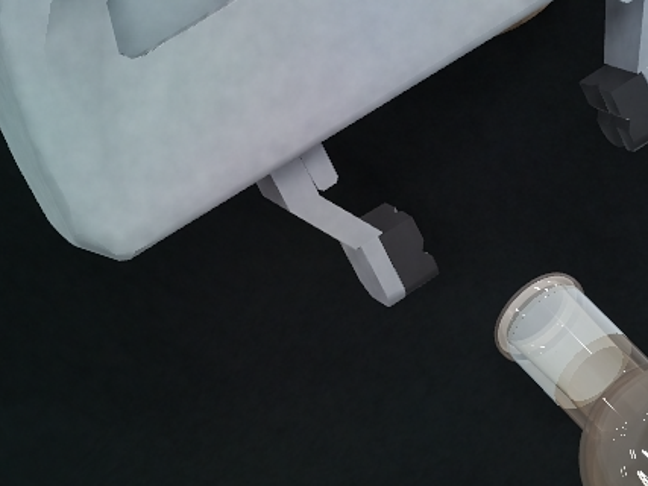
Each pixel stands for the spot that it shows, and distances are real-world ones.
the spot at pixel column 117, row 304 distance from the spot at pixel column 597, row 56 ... 15 centimetres
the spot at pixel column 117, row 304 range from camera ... 64 centimetres
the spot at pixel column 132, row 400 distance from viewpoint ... 62 centimetres
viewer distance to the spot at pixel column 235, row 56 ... 52 centimetres
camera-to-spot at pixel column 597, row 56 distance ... 66 centimetres
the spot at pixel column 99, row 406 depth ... 62 centimetres
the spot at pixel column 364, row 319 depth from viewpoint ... 63 centimetres
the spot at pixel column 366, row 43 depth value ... 53 centimetres
